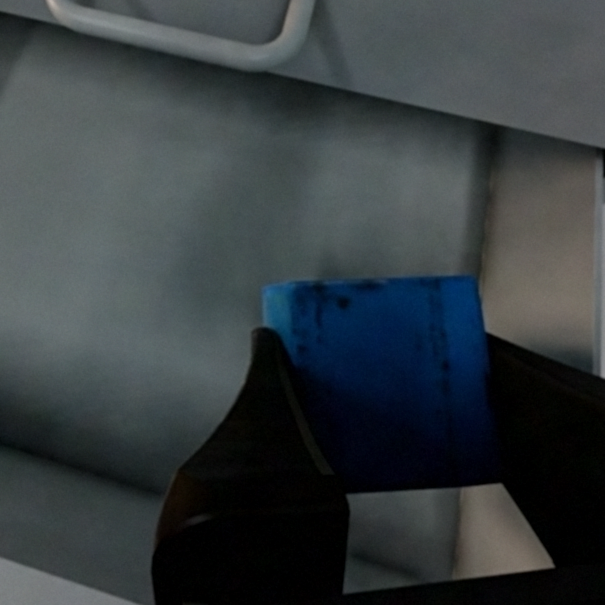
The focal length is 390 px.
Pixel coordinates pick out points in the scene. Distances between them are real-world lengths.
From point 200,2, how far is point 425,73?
0.073m

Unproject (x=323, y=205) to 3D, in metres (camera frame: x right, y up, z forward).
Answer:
(0.008, 0.053, 0.200)

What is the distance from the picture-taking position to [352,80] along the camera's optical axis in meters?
0.126

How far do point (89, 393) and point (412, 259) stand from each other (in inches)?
6.57

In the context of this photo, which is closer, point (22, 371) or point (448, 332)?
point (448, 332)

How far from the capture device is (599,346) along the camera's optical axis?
0.500ft

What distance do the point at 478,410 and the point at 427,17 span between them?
0.101m

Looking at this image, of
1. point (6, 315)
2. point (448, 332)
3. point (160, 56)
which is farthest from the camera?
point (160, 56)

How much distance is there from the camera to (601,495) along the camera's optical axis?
91mm

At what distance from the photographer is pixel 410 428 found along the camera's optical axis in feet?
0.349

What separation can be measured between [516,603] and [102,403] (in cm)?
16.1

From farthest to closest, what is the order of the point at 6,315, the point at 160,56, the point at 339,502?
the point at 160,56, the point at 6,315, the point at 339,502

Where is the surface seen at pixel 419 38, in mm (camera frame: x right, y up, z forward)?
(32, 76, 107)

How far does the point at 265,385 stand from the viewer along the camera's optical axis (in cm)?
8.7

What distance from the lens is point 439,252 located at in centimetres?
21.0

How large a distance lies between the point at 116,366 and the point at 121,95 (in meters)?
0.145

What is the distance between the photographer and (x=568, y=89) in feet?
0.402

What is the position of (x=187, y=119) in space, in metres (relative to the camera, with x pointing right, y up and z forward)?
(-0.064, 0.101, 0.188)

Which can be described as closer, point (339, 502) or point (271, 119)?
point (339, 502)

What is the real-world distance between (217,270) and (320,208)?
0.204 feet

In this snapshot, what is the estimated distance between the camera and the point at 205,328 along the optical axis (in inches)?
7.11

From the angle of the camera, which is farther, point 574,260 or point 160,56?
point 160,56

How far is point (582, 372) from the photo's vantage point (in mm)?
103
